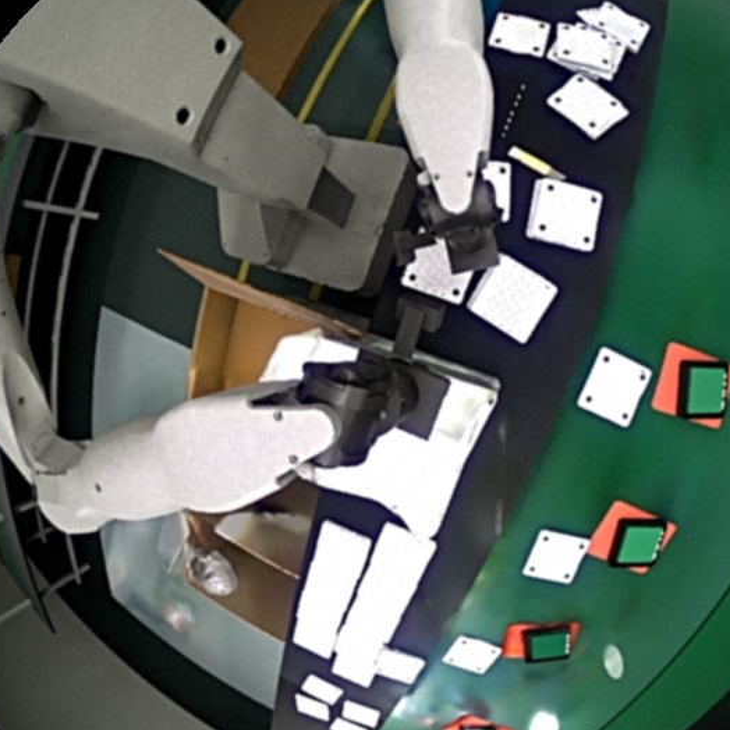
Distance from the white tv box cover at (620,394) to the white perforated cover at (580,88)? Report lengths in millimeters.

Close to 554 mm.

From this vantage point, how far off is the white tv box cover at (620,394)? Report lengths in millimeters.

515 mm or so.

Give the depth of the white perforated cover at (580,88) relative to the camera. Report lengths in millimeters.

Around 467 mm.

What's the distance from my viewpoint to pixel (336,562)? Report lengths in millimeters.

About 702 mm from the camera.

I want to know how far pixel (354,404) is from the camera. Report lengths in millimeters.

The camera is 243 mm from pixel (354,404).

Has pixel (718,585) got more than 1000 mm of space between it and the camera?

nope

